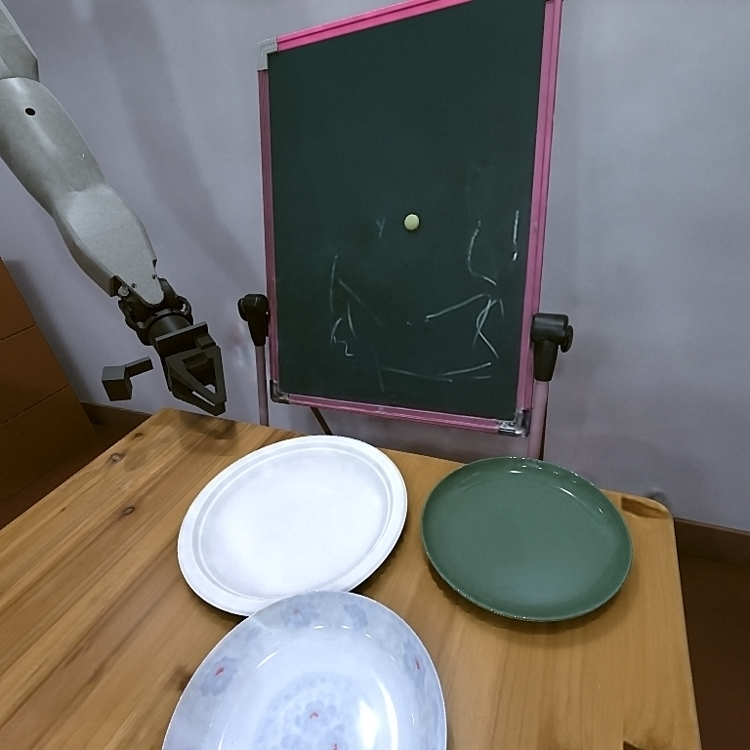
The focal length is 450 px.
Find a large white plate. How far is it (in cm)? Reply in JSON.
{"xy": [270, 544], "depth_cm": 45.4}
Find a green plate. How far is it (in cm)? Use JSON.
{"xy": [560, 560], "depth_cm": 39.3}
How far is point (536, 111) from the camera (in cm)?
65.9
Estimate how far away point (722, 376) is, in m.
0.891
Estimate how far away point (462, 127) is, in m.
0.707
